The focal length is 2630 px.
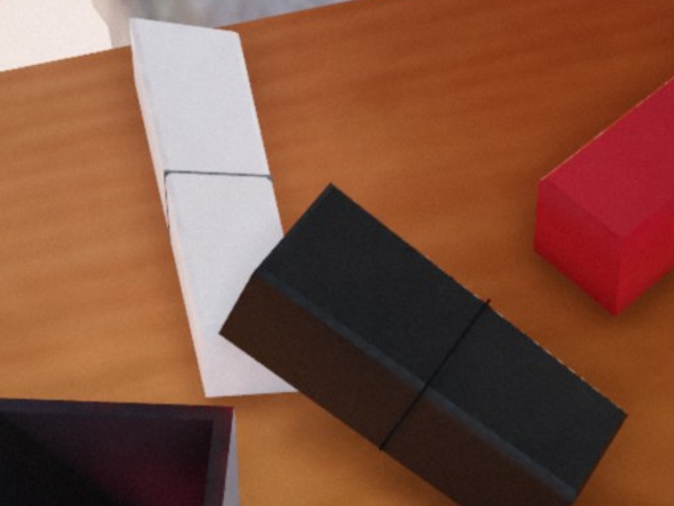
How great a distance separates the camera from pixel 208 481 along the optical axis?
0.416m

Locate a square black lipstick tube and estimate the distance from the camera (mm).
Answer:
(412,366), 445 mm

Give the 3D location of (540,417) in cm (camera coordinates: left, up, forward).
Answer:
(-3.5, -2.8, 44.7)

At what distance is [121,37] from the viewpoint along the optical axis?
2.108 feet

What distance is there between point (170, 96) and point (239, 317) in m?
0.068

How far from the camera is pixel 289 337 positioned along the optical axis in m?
0.453

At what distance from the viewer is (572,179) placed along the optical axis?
491mm

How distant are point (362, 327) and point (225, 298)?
0.125 feet

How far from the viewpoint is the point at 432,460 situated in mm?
456

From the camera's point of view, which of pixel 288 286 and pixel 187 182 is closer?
pixel 288 286

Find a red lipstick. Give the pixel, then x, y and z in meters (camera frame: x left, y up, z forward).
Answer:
[628, 208], at (-0.054, 0.008, 0.486)

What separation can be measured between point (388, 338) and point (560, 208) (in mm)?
61

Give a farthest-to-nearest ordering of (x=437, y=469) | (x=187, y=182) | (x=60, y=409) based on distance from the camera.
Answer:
(x=187, y=182)
(x=437, y=469)
(x=60, y=409)

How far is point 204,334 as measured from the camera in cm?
47.0

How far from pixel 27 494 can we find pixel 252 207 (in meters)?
0.077

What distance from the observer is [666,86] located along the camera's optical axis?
507 mm

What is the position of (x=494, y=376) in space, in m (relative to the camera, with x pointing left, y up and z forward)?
(-0.027, -0.021, 0.449)

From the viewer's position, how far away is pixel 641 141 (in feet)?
1.633

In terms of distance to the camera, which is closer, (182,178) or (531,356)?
(531,356)
